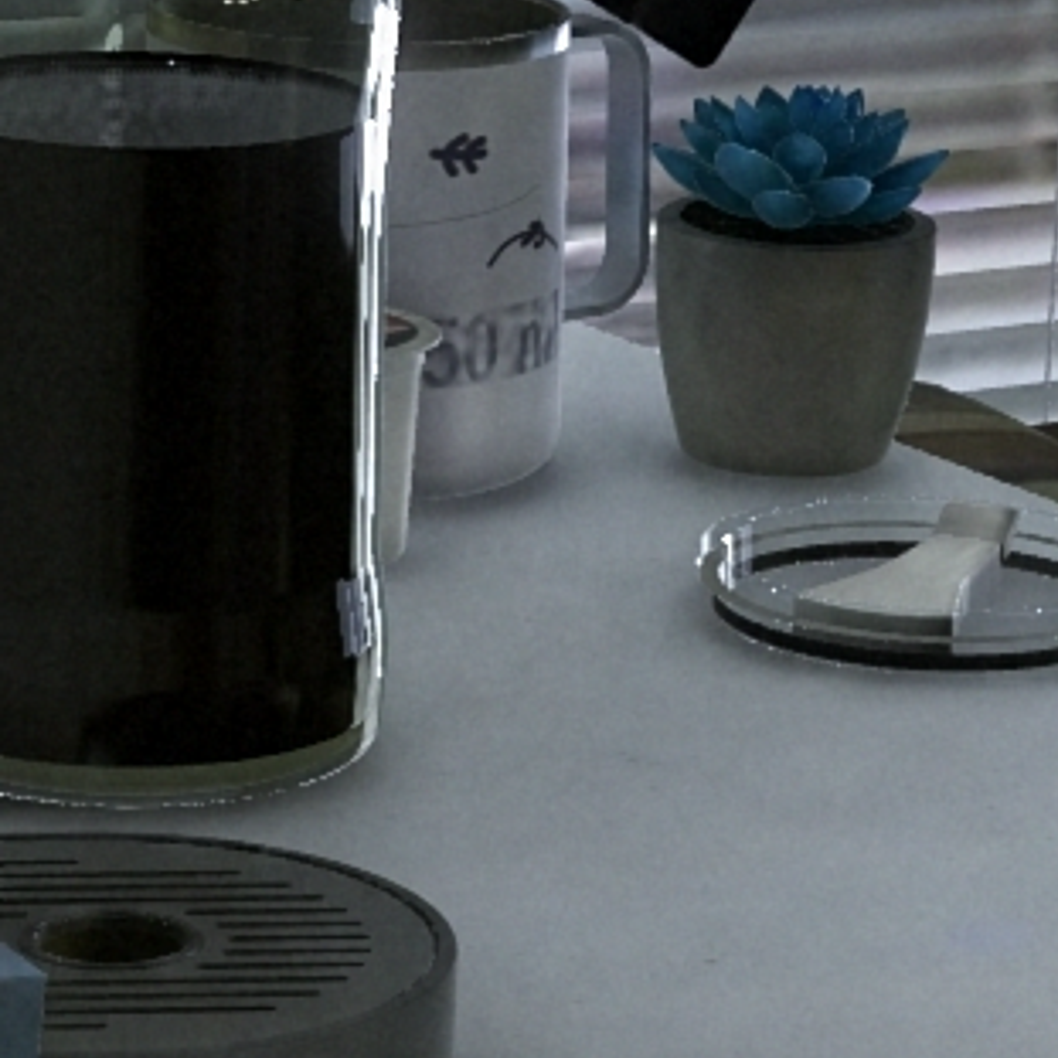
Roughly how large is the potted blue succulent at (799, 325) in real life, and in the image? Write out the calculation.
Physical span: about 8.3 cm
Edges: (799, 85), (799, 476)
Span in the image = 476 - 85 = 391 px
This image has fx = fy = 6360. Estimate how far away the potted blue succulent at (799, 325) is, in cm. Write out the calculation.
Distance = focal length * physical span / span in the image = 6360 * 8.3 / 391 = 135.0 cm
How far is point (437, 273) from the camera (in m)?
1.310
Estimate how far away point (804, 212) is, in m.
1.343
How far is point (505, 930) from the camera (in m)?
1.068
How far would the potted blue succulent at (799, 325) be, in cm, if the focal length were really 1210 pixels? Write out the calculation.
Distance = focal length * physical span / span in the image = 1210 * 8.3 / 391 = 25.7 cm
